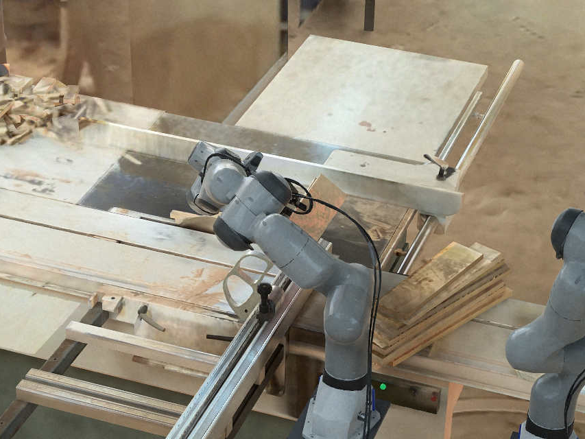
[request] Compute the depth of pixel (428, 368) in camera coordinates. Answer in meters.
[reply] about 4.33 meters
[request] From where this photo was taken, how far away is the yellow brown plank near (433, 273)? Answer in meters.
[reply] about 4.36 meters
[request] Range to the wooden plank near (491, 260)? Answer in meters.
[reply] about 4.45 meters
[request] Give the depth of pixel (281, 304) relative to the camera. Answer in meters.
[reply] about 4.38 meters
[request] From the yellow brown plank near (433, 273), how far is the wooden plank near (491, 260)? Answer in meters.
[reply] about 0.19 meters
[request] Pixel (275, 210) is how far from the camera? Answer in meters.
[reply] about 3.90 meters
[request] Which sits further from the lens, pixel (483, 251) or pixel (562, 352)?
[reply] pixel (483, 251)
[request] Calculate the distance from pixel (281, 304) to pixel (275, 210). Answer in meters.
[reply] about 0.54 meters
